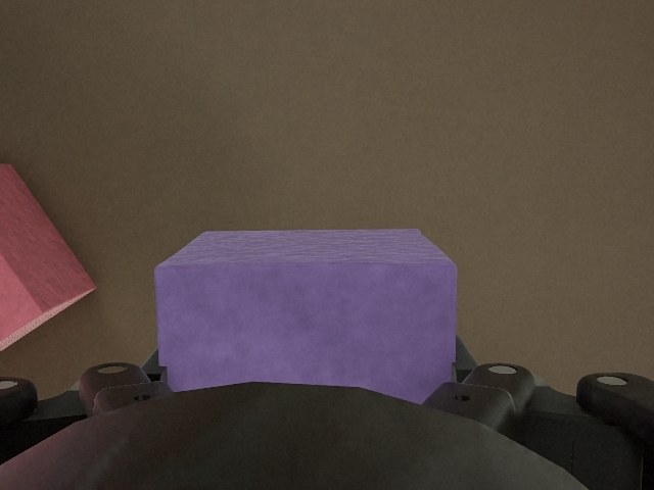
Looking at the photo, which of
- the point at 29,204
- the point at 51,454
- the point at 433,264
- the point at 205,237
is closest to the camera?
the point at 51,454

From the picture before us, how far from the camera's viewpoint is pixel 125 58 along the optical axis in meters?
0.29

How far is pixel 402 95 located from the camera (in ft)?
0.97

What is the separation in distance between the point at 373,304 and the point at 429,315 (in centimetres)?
1.2

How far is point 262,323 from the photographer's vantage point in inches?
5.86

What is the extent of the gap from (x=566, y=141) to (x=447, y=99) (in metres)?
0.05

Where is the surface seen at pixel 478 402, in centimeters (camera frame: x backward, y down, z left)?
(-10.7, 2.3, -2.2)

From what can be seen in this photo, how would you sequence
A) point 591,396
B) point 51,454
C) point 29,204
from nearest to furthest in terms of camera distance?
point 51,454
point 591,396
point 29,204

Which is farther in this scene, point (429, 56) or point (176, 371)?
point (429, 56)

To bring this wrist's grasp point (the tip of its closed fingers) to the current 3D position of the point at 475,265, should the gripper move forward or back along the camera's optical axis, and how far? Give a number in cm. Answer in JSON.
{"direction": "forward", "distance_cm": 11.5}

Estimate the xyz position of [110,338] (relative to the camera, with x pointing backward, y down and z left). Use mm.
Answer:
(-305, 39, 91)

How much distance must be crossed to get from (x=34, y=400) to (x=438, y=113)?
0.684 ft

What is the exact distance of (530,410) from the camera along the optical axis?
131 mm

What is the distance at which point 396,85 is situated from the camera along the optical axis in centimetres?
29.4

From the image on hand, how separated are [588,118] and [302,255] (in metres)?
0.19

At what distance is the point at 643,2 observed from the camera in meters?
0.29

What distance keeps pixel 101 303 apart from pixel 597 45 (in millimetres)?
229

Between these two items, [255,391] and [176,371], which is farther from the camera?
[176,371]

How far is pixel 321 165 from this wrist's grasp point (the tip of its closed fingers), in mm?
127

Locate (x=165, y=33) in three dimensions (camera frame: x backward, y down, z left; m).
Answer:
(-0.292, -0.085, 0.065)

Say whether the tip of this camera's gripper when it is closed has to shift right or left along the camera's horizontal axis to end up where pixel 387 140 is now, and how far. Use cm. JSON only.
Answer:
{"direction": "right", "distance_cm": 2.8}

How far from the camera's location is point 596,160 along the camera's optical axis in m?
0.30

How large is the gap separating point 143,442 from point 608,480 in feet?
0.35

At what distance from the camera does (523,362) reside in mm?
306

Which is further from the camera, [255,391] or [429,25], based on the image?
[429,25]

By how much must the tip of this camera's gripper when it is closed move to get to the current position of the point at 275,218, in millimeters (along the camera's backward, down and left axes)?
(-113, -41, 18)

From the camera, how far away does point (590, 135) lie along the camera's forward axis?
29.6 cm
